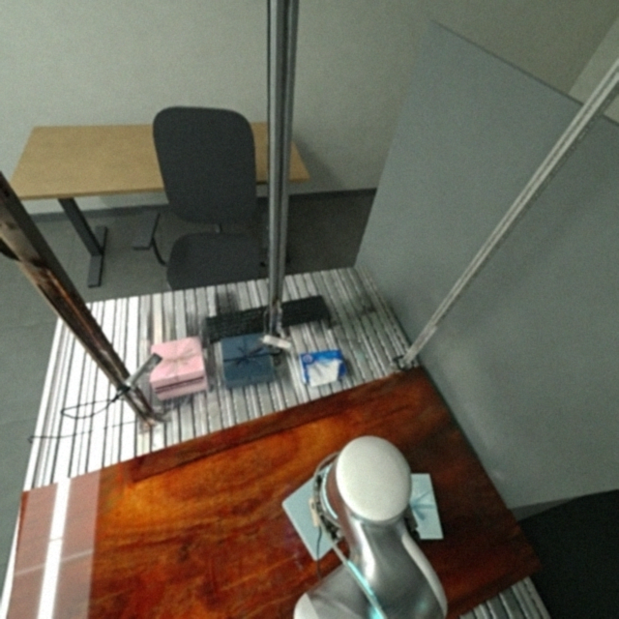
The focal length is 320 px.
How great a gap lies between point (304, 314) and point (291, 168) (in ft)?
3.570

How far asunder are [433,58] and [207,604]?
1449 millimetres

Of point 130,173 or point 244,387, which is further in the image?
point 130,173

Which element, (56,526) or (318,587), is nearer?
(318,587)

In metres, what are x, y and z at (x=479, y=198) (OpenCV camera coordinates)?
(0.421, -0.275, 0.801)

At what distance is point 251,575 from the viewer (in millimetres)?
771

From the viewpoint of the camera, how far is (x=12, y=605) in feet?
2.302

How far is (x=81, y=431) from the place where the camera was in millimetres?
923

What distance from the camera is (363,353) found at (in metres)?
1.186

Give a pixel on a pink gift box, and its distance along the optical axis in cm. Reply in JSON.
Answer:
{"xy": [182, 360], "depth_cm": 97.4}

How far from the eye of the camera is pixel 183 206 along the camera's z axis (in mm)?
1698

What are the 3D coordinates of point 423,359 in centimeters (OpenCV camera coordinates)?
(41.1, 18.0, 116.9)

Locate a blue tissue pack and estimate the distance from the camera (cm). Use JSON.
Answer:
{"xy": [316, 369], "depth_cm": 105.3}

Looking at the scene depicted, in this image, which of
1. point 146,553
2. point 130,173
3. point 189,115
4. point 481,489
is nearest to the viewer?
point 146,553

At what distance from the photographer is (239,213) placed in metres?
1.760

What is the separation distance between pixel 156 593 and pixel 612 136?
1.274 m

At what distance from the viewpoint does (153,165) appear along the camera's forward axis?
1.776m

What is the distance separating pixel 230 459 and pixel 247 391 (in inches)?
8.17

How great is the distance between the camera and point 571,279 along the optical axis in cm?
63.2
